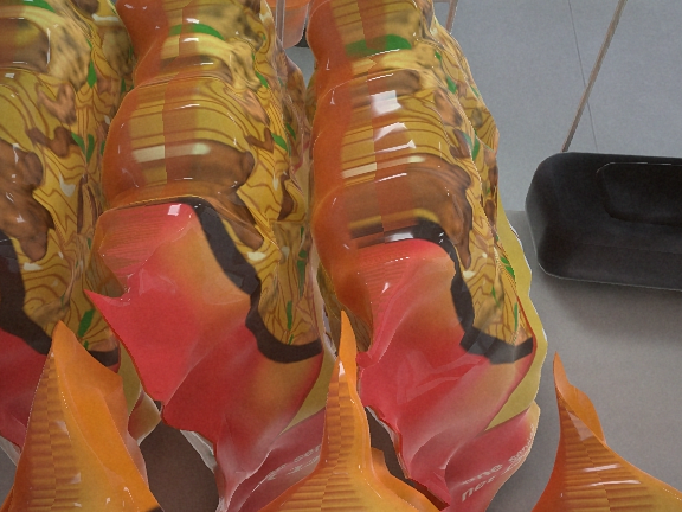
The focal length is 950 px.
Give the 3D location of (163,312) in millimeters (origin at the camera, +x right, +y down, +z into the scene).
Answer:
(-35, 11, 188)

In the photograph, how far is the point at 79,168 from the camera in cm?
22.8

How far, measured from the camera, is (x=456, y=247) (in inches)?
8.20

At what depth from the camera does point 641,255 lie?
1.081ft

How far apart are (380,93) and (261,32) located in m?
0.042

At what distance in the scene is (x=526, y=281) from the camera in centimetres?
26.8

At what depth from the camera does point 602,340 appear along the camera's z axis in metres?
0.331

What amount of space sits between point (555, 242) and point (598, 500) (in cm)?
16.6

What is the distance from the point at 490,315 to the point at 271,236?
0.055 meters

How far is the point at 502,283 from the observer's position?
22.6 centimetres

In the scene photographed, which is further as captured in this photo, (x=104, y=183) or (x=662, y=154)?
(x=662, y=154)

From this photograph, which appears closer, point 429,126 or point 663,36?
point 429,126

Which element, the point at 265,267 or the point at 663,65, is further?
the point at 663,65

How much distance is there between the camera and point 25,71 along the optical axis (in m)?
0.218

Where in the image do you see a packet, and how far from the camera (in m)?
[399,77], 0.232 m

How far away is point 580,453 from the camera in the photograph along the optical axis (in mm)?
181

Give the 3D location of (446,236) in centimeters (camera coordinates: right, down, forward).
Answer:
(2.3, -0.4, 20.7)

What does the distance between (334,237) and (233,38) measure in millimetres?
68
